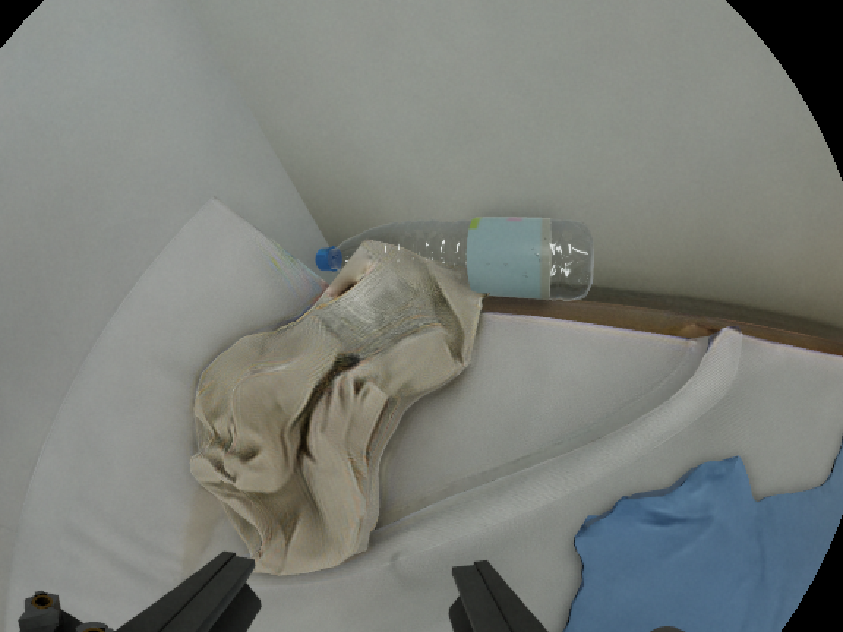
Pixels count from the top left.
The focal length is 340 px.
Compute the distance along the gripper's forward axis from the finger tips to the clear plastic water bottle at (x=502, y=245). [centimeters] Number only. 15.6
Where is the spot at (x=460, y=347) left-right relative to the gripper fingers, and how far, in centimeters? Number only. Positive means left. -7.2
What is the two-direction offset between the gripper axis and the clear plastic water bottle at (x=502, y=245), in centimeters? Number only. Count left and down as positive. -11.6, -19.6
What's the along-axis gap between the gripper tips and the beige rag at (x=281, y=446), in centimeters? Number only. 10.5
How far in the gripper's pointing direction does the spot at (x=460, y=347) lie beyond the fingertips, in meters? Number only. 0.157
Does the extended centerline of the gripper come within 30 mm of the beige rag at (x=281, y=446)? no
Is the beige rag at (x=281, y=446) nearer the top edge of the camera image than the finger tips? yes
